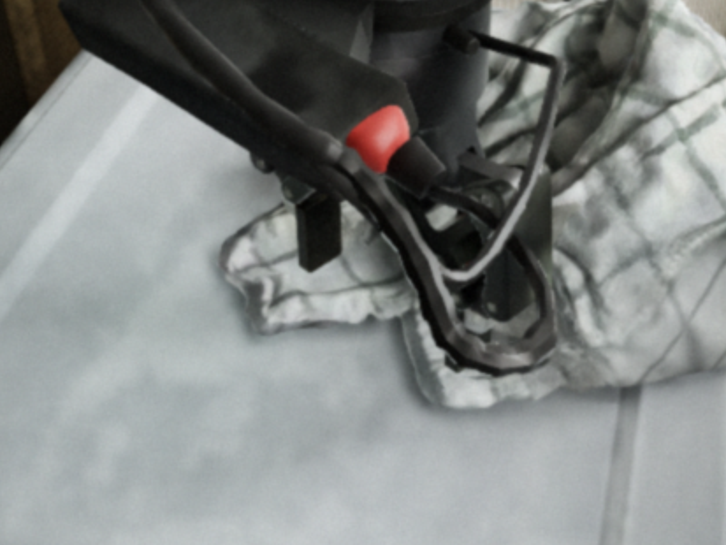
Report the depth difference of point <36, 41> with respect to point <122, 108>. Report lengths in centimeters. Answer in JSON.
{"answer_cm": 83.3}
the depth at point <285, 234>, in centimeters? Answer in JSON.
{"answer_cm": 61.7}
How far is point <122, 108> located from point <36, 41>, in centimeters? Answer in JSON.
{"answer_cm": 89.4}
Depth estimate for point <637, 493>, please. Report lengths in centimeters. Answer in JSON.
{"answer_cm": 49.1}
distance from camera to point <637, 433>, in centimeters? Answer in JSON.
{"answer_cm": 51.6}
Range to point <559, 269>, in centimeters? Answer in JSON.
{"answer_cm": 51.3}
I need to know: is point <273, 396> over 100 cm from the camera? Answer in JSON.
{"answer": false}
